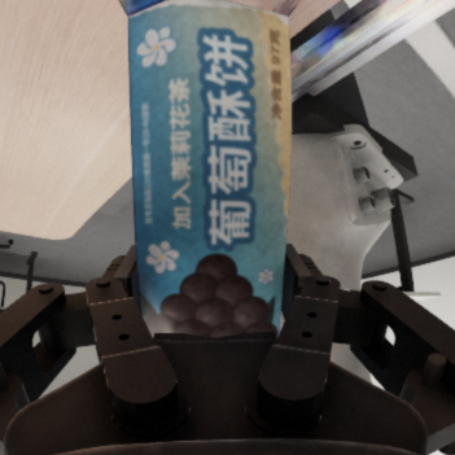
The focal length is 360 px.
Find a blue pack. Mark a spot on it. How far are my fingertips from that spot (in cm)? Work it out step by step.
Where the fingertips would meet: at (212, 267), depth ≈ 15.3 cm
Blue pack: at (210, 219), depth ≈ 11.9 cm
Ahead = object depth - fingertip depth = 11.9 - 15.3 = -3.4 cm
Right of the fingertips ≈ -0.1 cm
Down from the fingertips ≈ -2.1 cm
Total distance = √(ahead² + right² + down²) = √((-3.4)² + (-0.1)² + (-2.1)²) = 4.0 cm
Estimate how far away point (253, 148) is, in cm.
11.4
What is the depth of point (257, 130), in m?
0.112
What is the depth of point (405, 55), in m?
1.053
